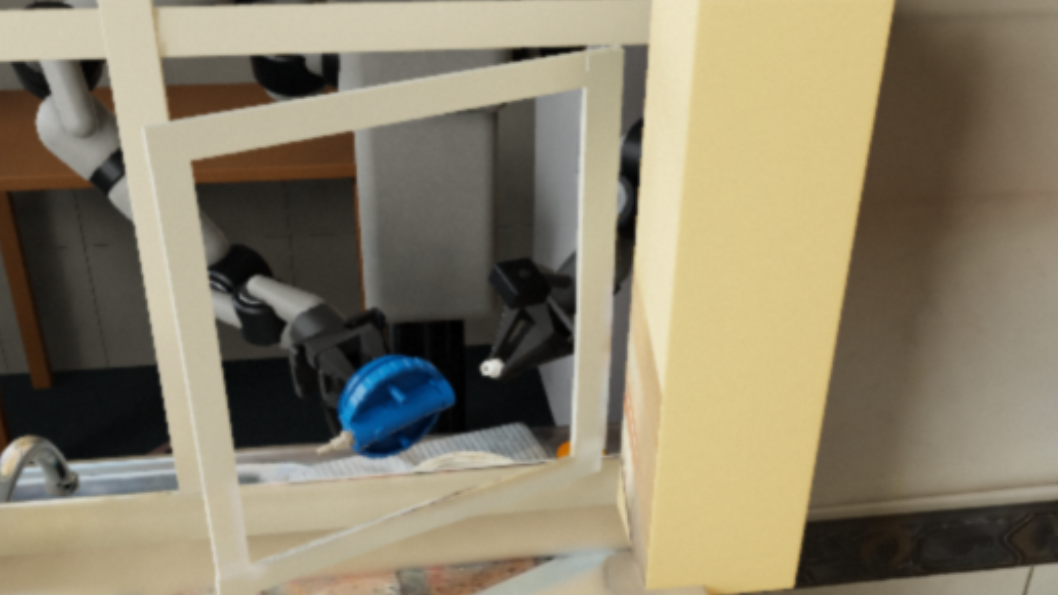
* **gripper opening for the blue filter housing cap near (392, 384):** 0.100 meters
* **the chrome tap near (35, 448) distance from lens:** 0.927 meters
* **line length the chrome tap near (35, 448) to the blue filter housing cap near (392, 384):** 0.337 meters
